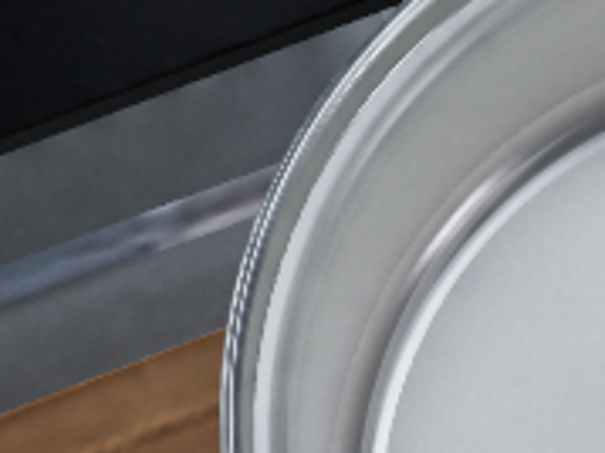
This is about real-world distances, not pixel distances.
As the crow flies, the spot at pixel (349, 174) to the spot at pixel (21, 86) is 60.4 centimetres.
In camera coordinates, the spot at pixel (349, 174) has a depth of 47.9 centimetres.
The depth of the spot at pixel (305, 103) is 126.3 centimetres.
